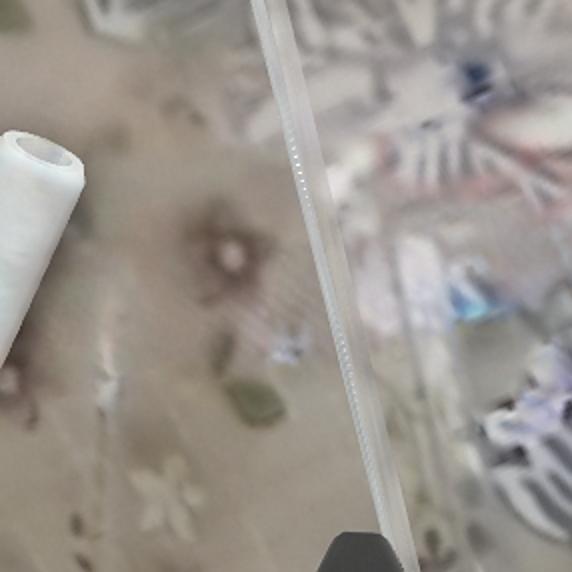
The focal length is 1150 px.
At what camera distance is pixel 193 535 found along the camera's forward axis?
0.15 m

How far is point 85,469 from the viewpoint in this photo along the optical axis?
0.15m

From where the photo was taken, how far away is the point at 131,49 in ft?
0.43

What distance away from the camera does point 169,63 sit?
0.13m

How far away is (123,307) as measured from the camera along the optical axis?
14.1cm

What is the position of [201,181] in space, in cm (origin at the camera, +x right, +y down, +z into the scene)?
(-1.0, -1.2, 13.5)

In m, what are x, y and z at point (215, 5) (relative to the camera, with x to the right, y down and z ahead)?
(-0.008, -0.031, 0.129)

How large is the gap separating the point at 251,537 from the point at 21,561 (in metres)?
0.03

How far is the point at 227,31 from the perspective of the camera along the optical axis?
129mm

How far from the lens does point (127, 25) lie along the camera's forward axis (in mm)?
130

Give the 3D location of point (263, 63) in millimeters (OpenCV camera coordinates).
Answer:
(-3, -25, 130)

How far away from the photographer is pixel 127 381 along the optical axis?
0.472 ft

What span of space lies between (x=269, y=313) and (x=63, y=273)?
0.03 m

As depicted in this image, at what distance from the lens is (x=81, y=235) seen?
13.9 centimetres
